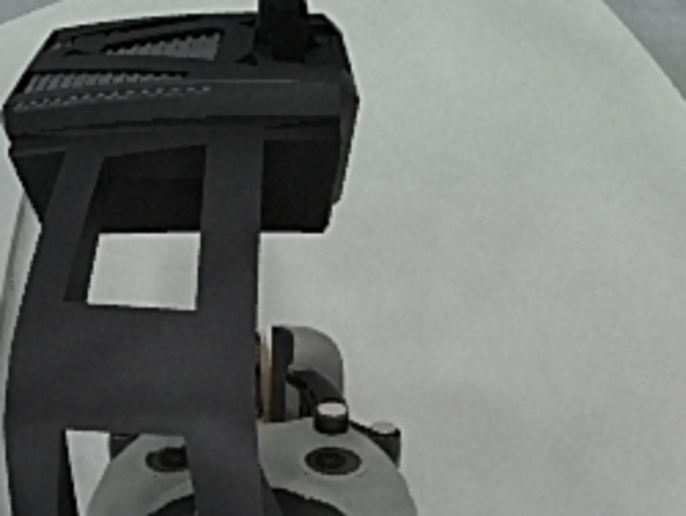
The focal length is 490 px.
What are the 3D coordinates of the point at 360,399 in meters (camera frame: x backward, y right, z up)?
(-0.240, 0.010, -0.071)

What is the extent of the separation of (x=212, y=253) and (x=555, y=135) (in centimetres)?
33.7

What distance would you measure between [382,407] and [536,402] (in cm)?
8.9

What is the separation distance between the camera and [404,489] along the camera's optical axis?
3.89 inches

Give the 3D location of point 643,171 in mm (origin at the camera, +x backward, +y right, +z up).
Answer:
(-335, 240, 74)

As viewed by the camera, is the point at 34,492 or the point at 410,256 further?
the point at 410,256

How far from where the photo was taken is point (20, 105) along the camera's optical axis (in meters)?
0.069

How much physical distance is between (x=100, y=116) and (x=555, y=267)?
27.7 cm

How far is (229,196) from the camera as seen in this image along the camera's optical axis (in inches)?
2.72

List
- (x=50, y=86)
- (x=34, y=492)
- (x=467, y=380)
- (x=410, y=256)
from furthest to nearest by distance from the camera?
(x=410, y=256)
(x=467, y=380)
(x=50, y=86)
(x=34, y=492)

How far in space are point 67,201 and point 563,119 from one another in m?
0.365

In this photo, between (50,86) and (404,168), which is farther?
(404,168)

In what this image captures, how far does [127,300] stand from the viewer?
0.813 ft

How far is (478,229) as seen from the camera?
29.1cm

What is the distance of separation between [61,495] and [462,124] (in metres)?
0.325

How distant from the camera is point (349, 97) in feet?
0.265

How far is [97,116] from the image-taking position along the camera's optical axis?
0.241 feet

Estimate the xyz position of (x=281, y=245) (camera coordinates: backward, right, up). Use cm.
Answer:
(-27.1, -3.4, 0.7)

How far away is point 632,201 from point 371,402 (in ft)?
0.810

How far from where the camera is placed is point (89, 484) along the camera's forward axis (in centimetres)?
20.4

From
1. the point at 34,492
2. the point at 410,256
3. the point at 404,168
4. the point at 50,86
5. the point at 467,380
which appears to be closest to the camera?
the point at 34,492

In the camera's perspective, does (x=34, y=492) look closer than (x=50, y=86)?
Yes

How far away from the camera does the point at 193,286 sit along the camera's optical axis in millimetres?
255
